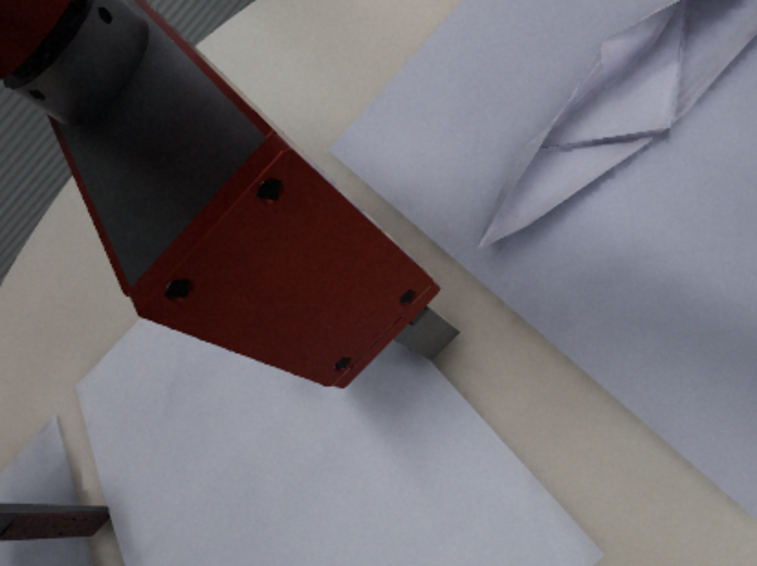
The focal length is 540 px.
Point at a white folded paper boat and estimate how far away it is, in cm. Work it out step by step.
Pixel: (644, 74)
Opposite edges: (623, 29), (694, 100)
Size in pixels = √((694 − 623)² + (100 − 29)²) = 100 px
Real size ≈ 4.6 cm
Depth = focal length × real size ÷ size in pixels = 540 × 4.6 ÷ 100 = 24.8 cm
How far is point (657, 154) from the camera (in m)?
0.248
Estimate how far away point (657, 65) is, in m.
0.254
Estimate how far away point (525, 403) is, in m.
0.238
